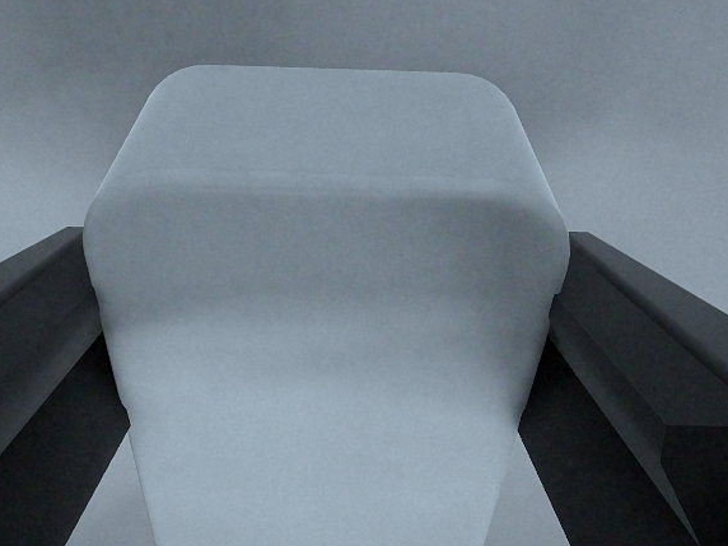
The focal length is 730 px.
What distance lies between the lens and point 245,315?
81mm

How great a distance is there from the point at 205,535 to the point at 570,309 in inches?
2.63

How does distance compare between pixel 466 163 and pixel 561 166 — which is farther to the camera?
pixel 561 166

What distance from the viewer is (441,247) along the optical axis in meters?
0.075

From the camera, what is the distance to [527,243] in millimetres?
75

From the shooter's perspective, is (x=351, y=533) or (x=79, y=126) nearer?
(x=351, y=533)

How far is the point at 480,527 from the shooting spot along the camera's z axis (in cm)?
10.7

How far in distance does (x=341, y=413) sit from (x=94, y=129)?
11.4 centimetres

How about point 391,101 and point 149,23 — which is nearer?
point 391,101

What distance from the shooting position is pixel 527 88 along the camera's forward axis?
0.146 metres

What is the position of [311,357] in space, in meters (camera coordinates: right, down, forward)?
(-0.006, 0.010, 0.085)

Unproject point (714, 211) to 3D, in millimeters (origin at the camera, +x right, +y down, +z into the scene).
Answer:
(72, -12, 154)

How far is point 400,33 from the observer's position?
0.144 m

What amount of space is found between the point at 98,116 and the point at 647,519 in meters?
0.149

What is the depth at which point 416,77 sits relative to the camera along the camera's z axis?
9.2 centimetres

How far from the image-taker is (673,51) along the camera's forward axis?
0.137 meters
